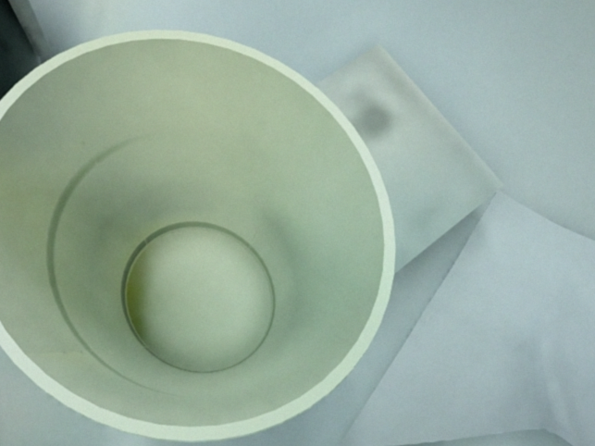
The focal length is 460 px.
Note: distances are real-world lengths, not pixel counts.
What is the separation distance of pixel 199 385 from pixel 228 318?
3.9cm

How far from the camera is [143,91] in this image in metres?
0.091

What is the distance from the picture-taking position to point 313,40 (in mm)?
212

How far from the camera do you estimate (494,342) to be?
0.175 m

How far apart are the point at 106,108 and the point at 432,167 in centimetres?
12.3

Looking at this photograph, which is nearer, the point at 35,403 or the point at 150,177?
the point at 150,177

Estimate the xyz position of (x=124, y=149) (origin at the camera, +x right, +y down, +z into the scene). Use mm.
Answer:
(-40, -17, 105)

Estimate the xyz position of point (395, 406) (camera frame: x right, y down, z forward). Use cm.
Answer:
(3.6, 6.7, 16.9)

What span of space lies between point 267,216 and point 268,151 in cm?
2.7

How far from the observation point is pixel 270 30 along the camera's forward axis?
210mm

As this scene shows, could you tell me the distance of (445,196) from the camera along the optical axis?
0.568 feet

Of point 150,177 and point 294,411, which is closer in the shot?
point 294,411

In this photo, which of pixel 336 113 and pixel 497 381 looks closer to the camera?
pixel 336 113

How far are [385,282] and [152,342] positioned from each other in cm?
9.5

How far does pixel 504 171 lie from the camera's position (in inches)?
8.14

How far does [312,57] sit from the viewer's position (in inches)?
8.23

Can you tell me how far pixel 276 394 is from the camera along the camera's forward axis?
0.077m
